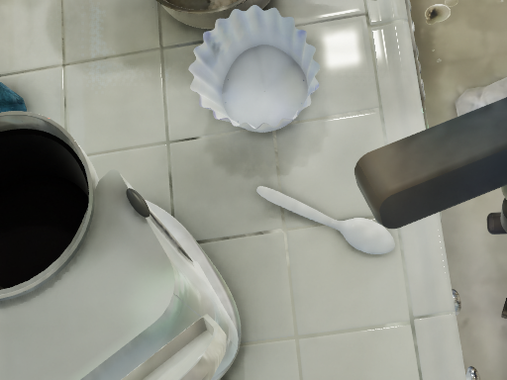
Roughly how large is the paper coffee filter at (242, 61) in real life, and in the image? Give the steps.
True size ≈ 12.4 cm
Edges: (204, 40), (310, 99)
Size in the image = √((310 - 204)² + (99 - 40)²) = 121 px
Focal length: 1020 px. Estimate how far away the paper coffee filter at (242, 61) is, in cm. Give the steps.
Depth = focal length · true size / size in the image = 1020 · 12.4 / 121 = 104.5 cm
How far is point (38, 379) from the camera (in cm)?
69.9
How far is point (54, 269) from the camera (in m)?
0.717
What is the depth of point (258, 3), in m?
1.080
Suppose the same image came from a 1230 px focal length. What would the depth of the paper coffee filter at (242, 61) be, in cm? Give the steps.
Depth = focal length · true size / size in the image = 1230 · 12.4 / 121 = 126.0 cm
